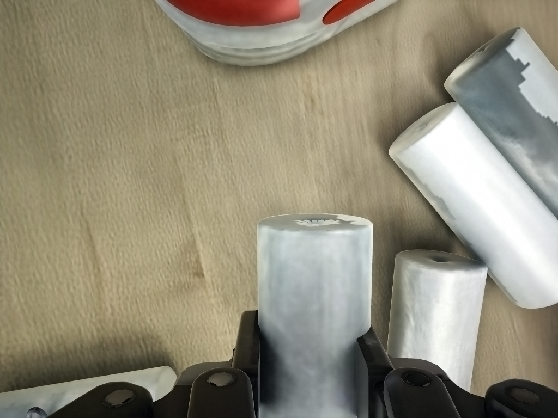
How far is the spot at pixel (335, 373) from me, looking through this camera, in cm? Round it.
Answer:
10 cm
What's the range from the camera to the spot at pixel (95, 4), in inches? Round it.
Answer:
6 in
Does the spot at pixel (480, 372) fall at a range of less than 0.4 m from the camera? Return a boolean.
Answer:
True
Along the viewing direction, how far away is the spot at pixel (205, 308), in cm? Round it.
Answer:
18 cm
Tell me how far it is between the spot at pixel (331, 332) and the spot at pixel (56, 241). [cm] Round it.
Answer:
13 cm
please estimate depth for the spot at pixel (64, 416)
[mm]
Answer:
72 mm
